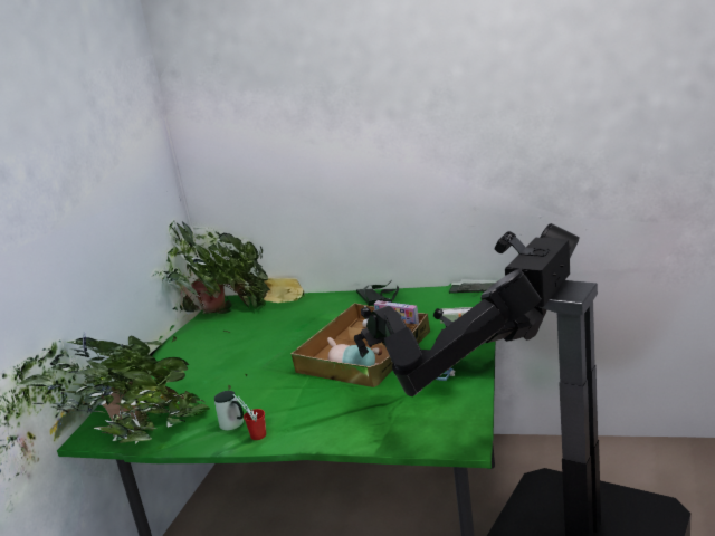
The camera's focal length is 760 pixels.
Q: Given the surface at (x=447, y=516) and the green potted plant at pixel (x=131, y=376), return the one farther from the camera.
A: the surface at (x=447, y=516)
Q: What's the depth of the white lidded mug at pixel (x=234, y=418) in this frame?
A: around 8.3 ft
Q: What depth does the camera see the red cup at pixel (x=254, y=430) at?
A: around 8.0 ft
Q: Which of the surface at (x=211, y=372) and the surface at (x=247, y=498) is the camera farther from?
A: the surface at (x=247, y=498)
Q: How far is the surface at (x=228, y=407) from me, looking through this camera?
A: around 8.2 ft
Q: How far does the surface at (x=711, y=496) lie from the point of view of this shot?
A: around 10.0 ft
